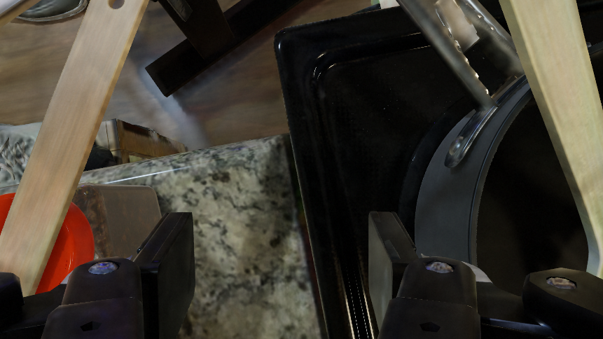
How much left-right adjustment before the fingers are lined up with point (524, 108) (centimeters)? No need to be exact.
right: 14 cm
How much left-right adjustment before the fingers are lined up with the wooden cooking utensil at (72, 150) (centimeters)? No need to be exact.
left: 9 cm
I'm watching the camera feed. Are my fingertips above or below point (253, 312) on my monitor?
above
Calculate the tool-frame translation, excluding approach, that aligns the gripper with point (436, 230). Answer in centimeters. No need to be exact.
right: 7 cm; down: 3 cm
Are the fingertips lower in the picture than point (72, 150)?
yes
